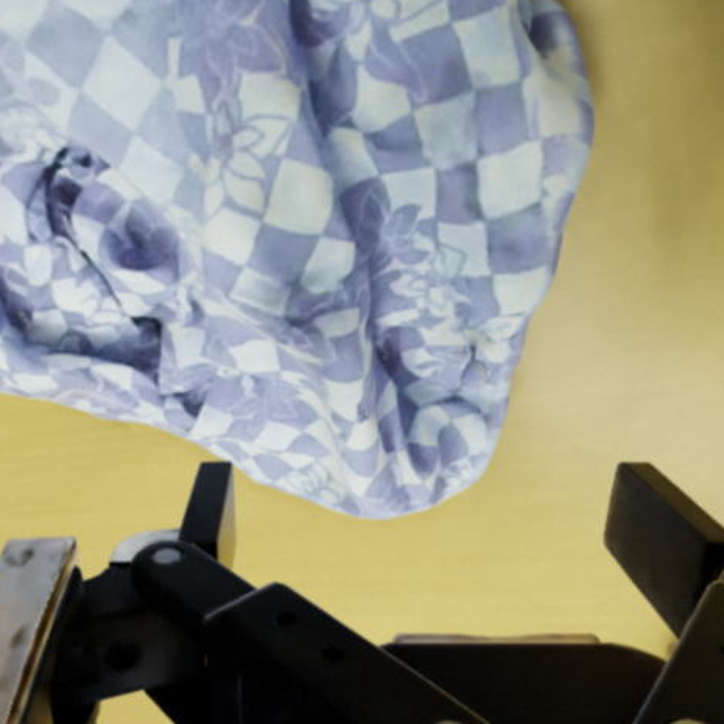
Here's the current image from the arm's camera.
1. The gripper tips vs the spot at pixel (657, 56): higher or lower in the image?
Lower.
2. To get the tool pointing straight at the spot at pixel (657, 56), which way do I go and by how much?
Right: 7.3 centimetres, up: 9.8 centimetres.
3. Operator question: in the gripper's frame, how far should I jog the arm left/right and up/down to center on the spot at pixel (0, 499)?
Left: 20.1 centimetres, down: 11.4 centimetres.
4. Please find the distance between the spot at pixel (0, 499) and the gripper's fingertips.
31.1 centimetres.
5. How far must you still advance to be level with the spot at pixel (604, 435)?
9.4 centimetres.
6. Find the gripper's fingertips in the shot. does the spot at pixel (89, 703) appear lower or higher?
Lower.
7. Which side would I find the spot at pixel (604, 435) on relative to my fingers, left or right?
Right.
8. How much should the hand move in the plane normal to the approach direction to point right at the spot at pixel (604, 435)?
Right: 9.0 centimetres, down: 2.9 centimetres.
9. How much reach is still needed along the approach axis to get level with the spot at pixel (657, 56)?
6.5 centimetres.
